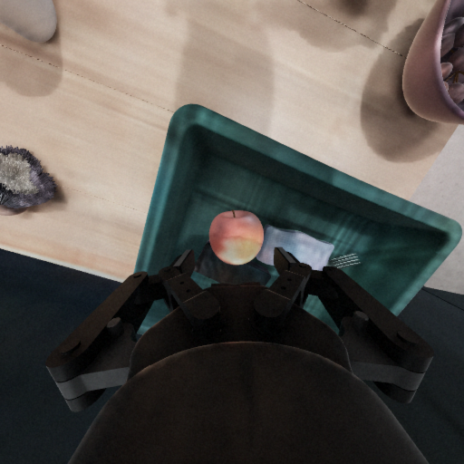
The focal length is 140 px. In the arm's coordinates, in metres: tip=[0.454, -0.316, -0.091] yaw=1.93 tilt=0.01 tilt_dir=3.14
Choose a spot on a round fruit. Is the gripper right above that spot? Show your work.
Round fruit: pixel (240, 227)
Going straight down, the gripper lands at: (233, 251)
Offset right in the image ≈ 0.009 m
Offset up in the image ≈ 0.029 m
Image right, in the arm's axes = (cos(yaw), sin(yaw)) = (cos(1.93), sin(1.93)) = (-0.352, 0.936)
Image up, in the arm's axes = (-sin(yaw), cos(yaw)) = (-0.936, -0.352)
Move = offset right * image right + offset up * image up = 0.009 * (-0.352, 0.936) + 0.029 * (-0.936, -0.352) = (-0.030, -0.002) m
Goal = tip + move = (0.454, -0.316) + (-0.030, -0.002) = (0.424, -0.318) m
Length of the move = sqrt((-0.030)^2 + (-0.002)^2) = 0.030 m
Lined up (within 0.02 m)? 0.030 >= 0.02, so no
